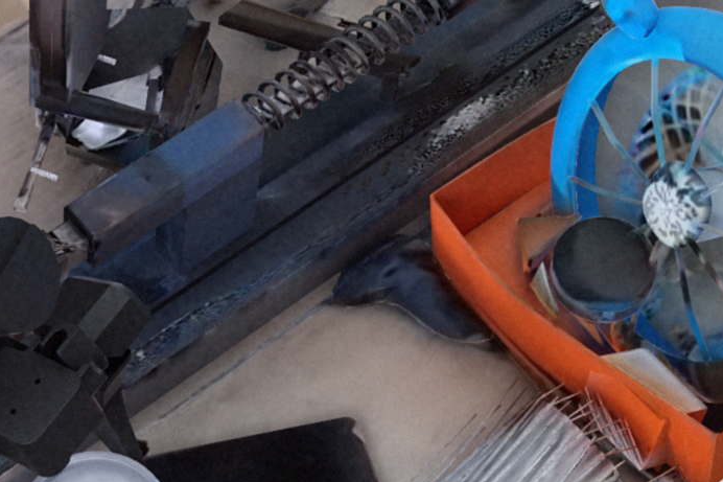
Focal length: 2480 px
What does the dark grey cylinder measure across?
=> Edge to edge, the dark grey cylinder spans 0.06 metres.
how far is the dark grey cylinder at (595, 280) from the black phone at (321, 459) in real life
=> Measured point to point, the black phone at (321, 459) and the dark grey cylinder at (595, 280) are 0.20 metres apart.
